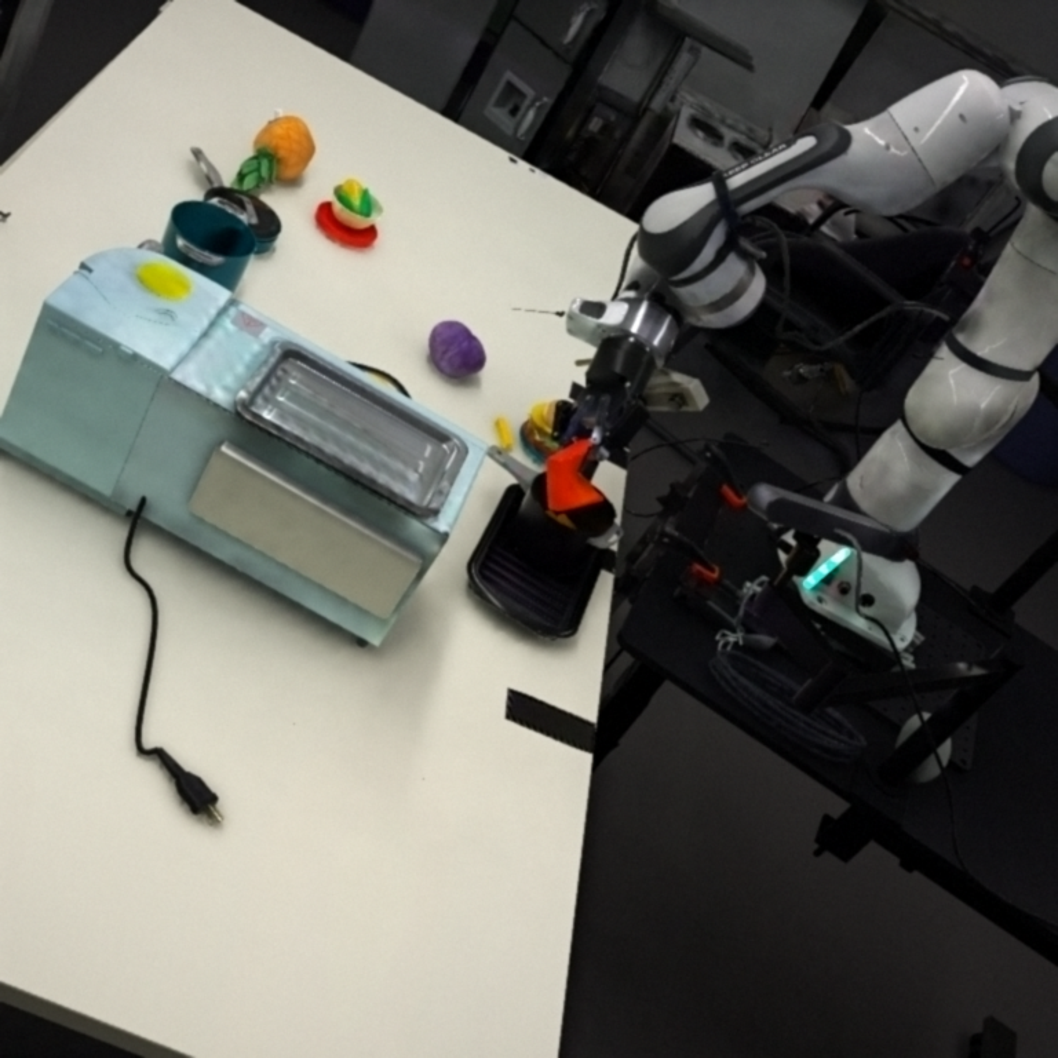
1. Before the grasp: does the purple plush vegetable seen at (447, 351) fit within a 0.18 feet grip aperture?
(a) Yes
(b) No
(b) No
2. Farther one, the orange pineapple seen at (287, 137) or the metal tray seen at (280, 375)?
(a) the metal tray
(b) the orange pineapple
(b) the orange pineapple
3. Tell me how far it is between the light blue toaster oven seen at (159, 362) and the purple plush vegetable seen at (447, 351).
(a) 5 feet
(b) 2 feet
(b) 2 feet
